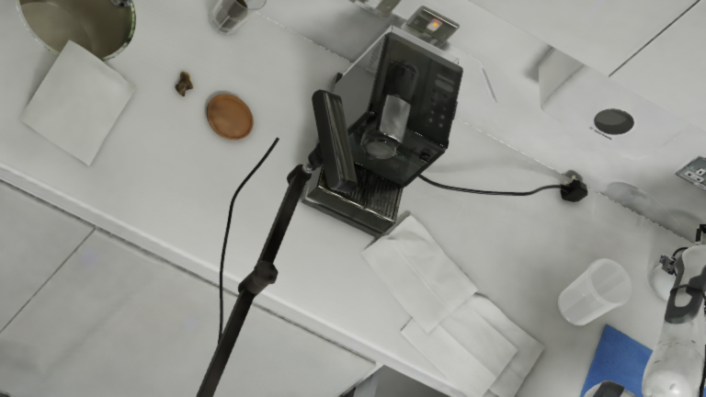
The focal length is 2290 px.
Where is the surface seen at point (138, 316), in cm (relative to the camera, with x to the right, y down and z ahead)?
(-41.0, 22.5, 438.0)

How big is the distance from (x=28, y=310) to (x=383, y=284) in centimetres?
69.9

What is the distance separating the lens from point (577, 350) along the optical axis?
4496mm

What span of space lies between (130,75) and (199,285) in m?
0.41

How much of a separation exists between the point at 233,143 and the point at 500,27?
0.55 meters

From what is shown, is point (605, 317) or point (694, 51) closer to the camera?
point (694, 51)

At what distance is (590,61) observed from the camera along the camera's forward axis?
3.92 metres

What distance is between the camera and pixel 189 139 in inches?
168.30

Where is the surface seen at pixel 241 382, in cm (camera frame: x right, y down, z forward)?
(-21.9, 36.1, 449.5)

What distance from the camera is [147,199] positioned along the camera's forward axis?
164.25 inches

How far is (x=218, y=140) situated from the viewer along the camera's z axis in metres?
4.30

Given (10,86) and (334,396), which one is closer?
(10,86)

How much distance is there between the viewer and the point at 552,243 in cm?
458.4

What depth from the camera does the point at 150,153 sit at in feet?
13.84

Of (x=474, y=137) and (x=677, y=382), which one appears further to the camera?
(x=474, y=137)

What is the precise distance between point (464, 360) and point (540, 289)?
0.872ft

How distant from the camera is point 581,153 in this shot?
4608 millimetres
